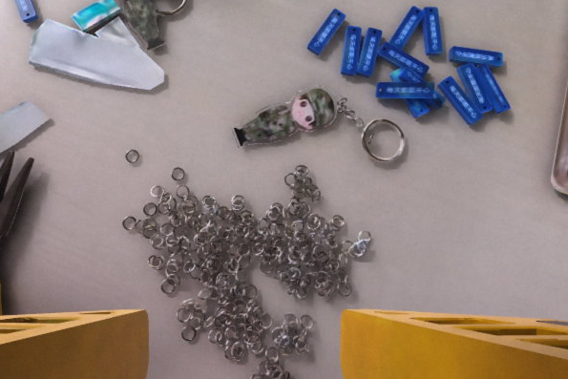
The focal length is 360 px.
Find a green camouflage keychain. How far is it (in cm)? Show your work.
Position in the image: (305, 112)
Opposite edges: (238, 141), (332, 100)
Size in pixels = √((332 - 238)² + (141 - 100)²) = 103 px
True size ≈ 5.7 cm
Distance = focal length × true size / size in pixels = 360 × 5.7 / 103 = 19.9 cm
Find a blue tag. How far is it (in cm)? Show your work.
Position in the image: (460, 105)
Opposite edges: (443, 80), (476, 121)
Size in pixels = √((476 - 443)² + (121 - 80)²) = 53 px
True size ≈ 2.9 cm
Distance = focal length × true size / size in pixels = 360 × 2.9 / 53 = 19.7 cm
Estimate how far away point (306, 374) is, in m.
0.181
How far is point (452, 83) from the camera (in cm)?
20.5
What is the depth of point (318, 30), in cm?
21.3
